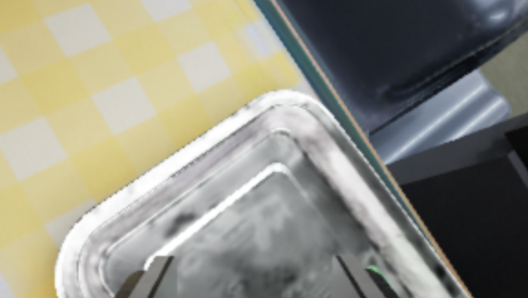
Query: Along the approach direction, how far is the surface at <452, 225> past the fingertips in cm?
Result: 27.0 cm
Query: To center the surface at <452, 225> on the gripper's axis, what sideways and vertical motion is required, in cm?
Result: 19.9 cm right, 5.8 cm down
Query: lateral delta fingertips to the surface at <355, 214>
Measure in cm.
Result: 6.7 cm right
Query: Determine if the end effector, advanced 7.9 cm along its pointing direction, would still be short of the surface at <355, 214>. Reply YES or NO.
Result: YES
